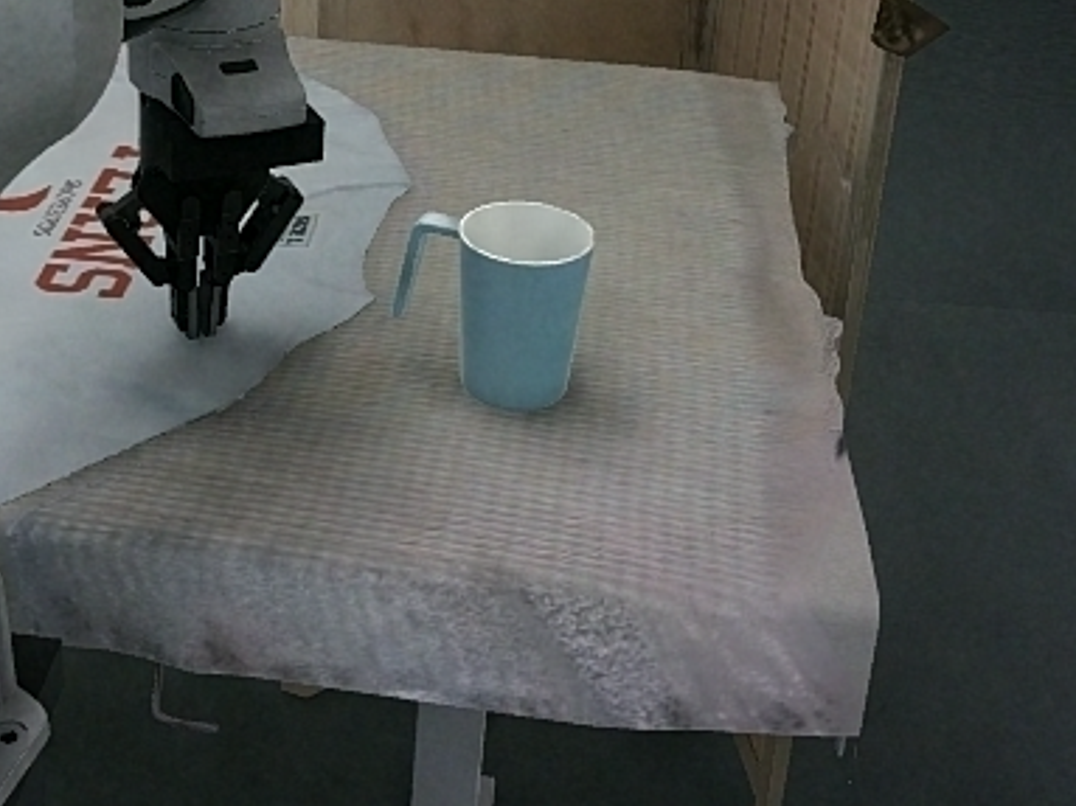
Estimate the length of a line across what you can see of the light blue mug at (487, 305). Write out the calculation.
Actual span ~ 11.8 cm
Opposite edges: (469, 395), (508, 202)
Span in the image = sqrt((508 - 469)**2 + (395 - 202)**2) = 197 px
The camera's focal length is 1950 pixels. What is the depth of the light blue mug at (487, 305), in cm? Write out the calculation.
Depth = focal length * actual span / span in the image = 1950 * 11.8 / 197 = 116.8 cm
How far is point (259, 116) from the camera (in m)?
1.064
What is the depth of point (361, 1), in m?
1.732
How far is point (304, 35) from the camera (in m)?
1.721
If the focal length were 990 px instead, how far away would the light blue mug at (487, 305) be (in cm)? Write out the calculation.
Depth = focal length * actual span / span in the image = 990 * 11.8 / 197 = 59.3 cm
